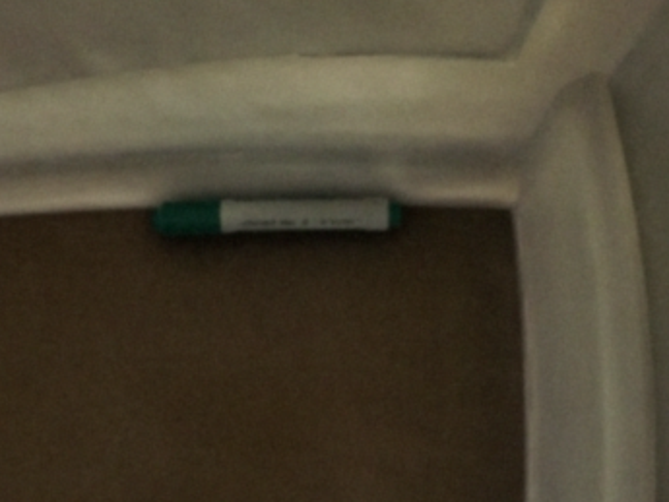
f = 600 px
how far the marker located at (x=187, y=216) from the point at (x=92, y=138)
Give it in mm. Answer: 62mm
depth from camera for the marker located at (x=187, y=216)
Give it in mm. Answer: 285mm
camera to the point at (x=565, y=200) distance pls
Give it in mm. Answer: 244mm
quick q: the point at (x=92, y=138) under 500mm from the cam? (Y/N) Answer: Y
Find the distance between the point at (x=503, y=140) and the point at (x=476, y=159). Give it in mm. Answer: 20mm
From where this photo was taken, how far away is the point at (x=476, y=159), in mm? Answer: 302mm
So how far away from us is the point at (x=503, y=140) in this picture, in mm? Answer: 288mm
Tell me the distance from the camera to the point at (x=206, y=336). Give it in mm. Answer: 286mm
